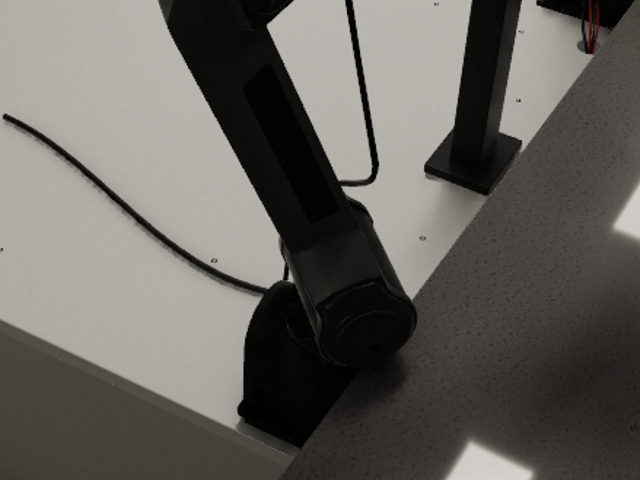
the depth at the spot at (608, 137)? (in centimetres) A rough figure will do.
Answer:
92 centimeters
Given the spot at (611, 269) and the spot at (387, 19), return the one closer to the camera.
Answer:
the spot at (611, 269)
The spot at (541, 186) — depth? (in centimetres) A rough figure will do.
Answer:
87 centimeters
How much farther off is the spot at (522, 73) than the spot at (213, 343)? (in centimetres) A rough figure will do.
Answer:
25 centimeters
What's the depth of the spot at (492, 275) in this frame? (in centimetres) A rough figure will do.
Answer:
81 centimeters
Any idea how far the spot at (541, 186) is from the spot at (611, 269)? (in centimetres) A rough figure will do.
Answer:
9 centimeters
Straight-line distance, the spot at (522, 73) to the spot at (608, 137)? (in centimetres) A rough figure will do.
Answer:
24 centimeters
